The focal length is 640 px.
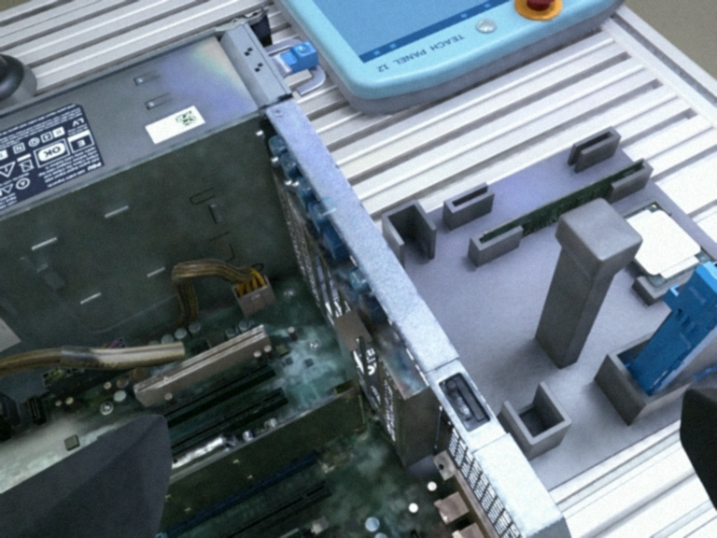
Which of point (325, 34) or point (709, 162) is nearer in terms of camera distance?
point (709, 162)

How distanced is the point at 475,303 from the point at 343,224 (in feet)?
0.614

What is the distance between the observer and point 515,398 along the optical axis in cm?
40.6

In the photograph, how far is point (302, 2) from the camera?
57.0 cm

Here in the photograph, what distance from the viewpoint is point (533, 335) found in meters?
0.427

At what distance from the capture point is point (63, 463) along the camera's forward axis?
87 millimetres

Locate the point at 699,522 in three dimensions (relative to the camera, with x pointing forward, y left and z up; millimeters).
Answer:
(379, -201, -149)

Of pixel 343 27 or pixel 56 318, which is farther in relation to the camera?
pixel 343 27

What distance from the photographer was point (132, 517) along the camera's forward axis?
9.1 centimetres

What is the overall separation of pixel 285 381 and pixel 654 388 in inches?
8.48

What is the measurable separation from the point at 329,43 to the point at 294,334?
0.872 ft

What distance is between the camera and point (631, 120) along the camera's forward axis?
0.526 m

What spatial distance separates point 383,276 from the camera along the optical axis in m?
0.268

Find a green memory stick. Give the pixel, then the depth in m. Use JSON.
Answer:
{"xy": [529, 227], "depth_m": 0.456}

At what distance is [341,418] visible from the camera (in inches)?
13.62

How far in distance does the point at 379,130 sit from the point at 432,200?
3.74 inches

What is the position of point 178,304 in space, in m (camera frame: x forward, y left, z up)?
(0.418, 0.117, -0.023)

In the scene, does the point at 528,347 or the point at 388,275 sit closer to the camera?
the point at 388,275
